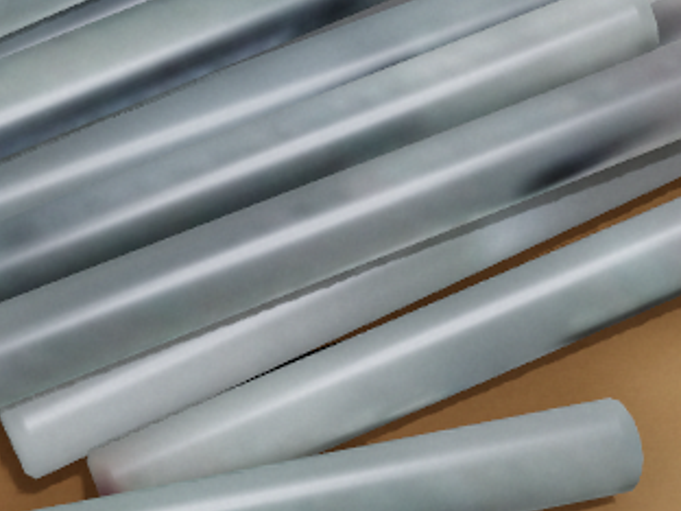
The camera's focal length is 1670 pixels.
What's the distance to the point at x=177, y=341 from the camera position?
The point at x=177, y=341 lies at roughly 6.5 inches from the camera.
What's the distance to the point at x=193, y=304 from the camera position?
The point at x=193, y=304 lies at roughly 6.3 inches from the camera.
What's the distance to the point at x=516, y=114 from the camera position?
The point at x=516, y=114 lies at roughly 6.6 inches from the camera.
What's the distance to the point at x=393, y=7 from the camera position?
The point at x=393, y=7 lies at roughly 6.9 inches from the camera.
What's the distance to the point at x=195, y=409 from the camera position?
The point at x=195, y=409 lies at roughly 6.5 inches from the camera.
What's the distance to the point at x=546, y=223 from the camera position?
The point at x=546, y=223 lies at roughly 6.9 inches from the camera.
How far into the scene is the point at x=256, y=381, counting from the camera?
In camera coordinates, the point at x=256, y=381 has a depth of 6.6 inches.
